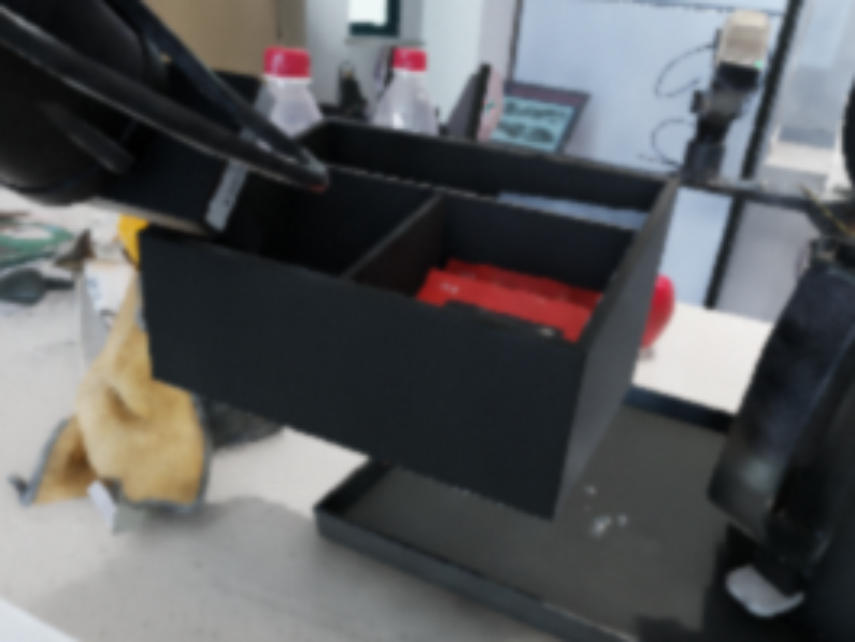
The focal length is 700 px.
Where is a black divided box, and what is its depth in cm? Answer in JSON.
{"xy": [311, 356], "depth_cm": 22.8}
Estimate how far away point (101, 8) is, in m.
0.183
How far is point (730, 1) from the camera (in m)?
1.542
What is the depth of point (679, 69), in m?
1.634
